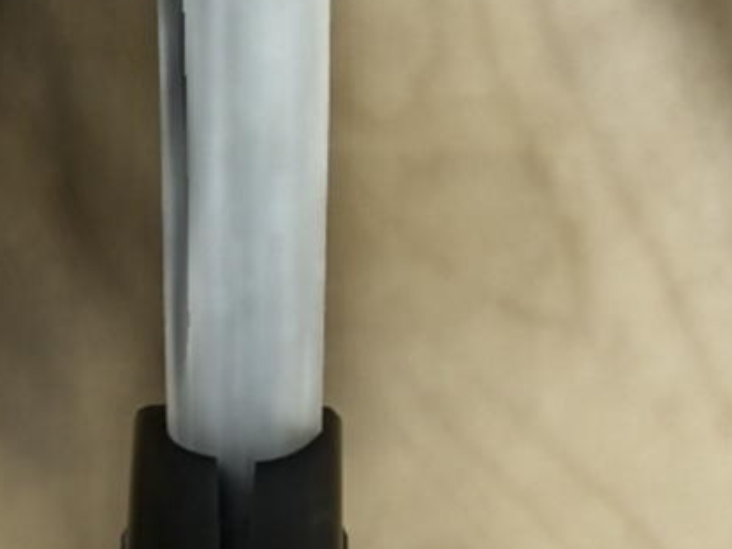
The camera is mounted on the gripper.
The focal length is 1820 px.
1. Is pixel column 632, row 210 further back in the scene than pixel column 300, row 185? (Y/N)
Y
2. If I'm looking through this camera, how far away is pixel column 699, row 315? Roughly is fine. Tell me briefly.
Maybe 18 centimetres.
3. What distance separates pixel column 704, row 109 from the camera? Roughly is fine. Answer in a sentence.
The camera is 18 centimetres from pixel column 704, row 109.
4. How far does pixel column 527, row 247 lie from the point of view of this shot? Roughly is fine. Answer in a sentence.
Its depth is about 18 centimetres.
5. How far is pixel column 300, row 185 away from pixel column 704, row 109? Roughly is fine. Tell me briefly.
Around 5 centimetres.
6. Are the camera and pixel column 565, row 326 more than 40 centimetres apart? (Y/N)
N
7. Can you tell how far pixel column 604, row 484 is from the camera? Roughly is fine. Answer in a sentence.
It's 19 centimetres away.
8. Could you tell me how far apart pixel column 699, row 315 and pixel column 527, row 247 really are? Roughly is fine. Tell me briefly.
Roughly 2 centimetres.
